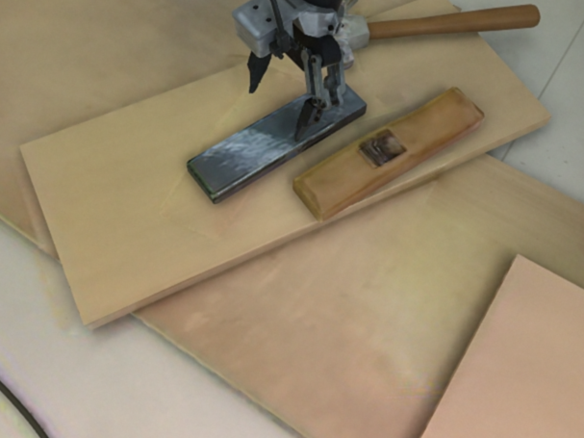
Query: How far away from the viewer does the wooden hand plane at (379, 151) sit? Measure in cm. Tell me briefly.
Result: 68.9 cm, roughly.
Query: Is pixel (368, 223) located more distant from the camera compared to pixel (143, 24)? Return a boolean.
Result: False
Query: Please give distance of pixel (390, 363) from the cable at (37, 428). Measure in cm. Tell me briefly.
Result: About 35.0 cm apart.
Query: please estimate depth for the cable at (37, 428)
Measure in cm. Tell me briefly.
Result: 58.4 cm or so.
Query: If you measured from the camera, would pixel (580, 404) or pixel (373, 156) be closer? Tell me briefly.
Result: That would be pixel (580, 404).
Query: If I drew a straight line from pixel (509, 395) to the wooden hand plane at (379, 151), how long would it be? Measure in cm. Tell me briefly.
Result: Around 29.1 cm.
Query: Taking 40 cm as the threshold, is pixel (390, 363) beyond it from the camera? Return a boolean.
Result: True
